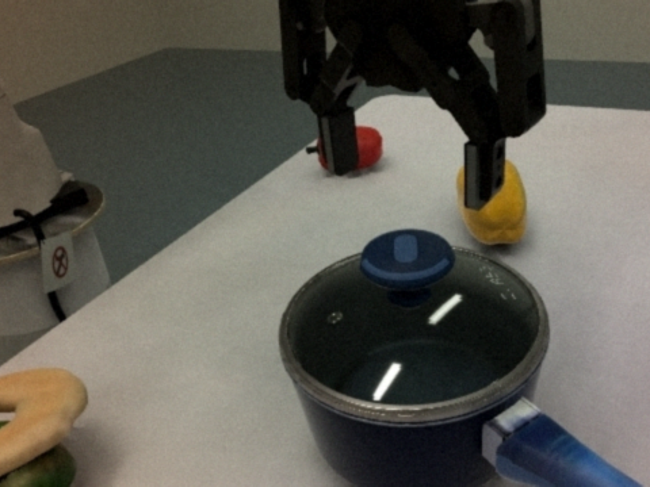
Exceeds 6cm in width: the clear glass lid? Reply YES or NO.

YES

